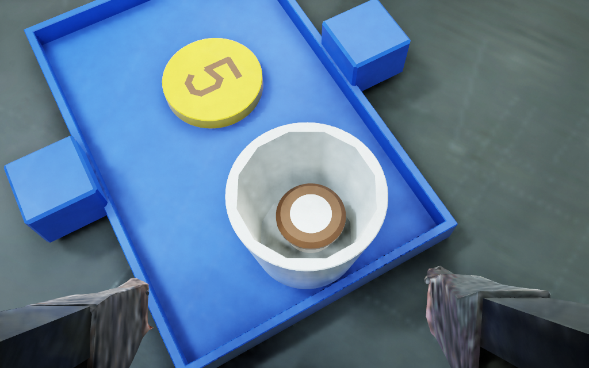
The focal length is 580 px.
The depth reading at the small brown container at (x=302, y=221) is 7.0 in.
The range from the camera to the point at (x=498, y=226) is 7.9 in.
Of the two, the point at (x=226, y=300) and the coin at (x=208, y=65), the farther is the coin at (x=208, y=65).
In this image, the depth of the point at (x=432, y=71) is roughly 9.1 in.
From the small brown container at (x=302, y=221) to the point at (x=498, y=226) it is 2.9 in.
